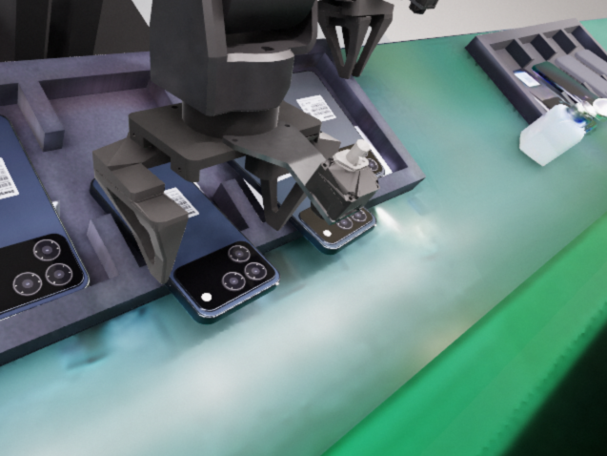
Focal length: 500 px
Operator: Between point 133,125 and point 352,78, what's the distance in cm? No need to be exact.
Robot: Approximately 39 centimetres
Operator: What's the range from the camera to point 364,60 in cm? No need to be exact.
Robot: Approximately 60 centimetres
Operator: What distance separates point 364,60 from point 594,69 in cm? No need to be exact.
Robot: Approximately 74 centimetres
